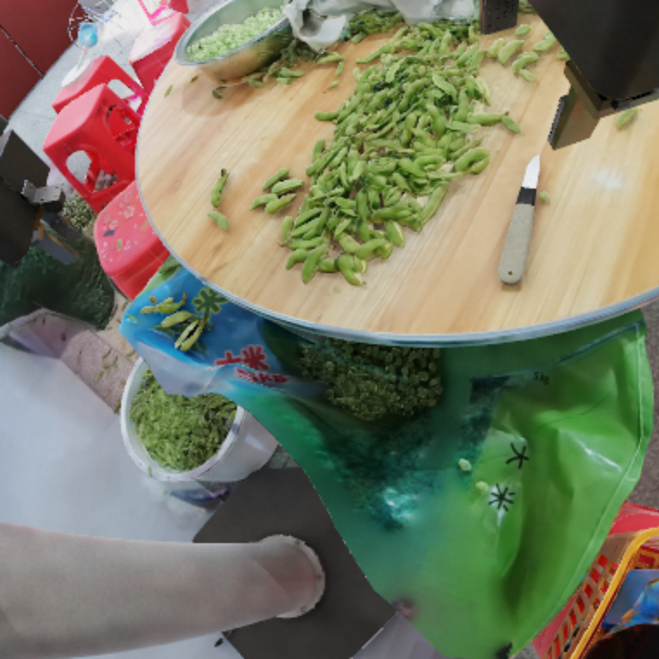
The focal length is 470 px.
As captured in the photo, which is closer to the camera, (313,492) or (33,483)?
(313,492)

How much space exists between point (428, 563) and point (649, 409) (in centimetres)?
27.3

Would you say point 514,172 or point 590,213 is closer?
point 590,213

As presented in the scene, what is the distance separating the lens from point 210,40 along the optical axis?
26.17 inches

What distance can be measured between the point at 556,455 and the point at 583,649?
0.616ft

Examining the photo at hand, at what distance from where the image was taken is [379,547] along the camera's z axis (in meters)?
0.470

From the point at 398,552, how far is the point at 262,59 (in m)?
0.695

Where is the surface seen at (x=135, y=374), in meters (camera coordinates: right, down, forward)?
(-0.528, 0.138, 1.207)

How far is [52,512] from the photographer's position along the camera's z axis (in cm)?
142.7

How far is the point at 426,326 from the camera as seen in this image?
15.62 inches

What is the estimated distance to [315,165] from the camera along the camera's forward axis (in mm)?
497

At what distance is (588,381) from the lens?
1.356ft

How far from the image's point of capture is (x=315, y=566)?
100.7 cm

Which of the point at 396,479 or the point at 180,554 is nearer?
the point at 396,479

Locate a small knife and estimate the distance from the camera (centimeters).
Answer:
(516, 274), 36.9 centimeters

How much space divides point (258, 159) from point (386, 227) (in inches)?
9.04

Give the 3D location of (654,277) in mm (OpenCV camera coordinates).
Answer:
(274, -32, 326)

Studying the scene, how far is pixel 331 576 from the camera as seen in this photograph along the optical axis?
39.20 inches
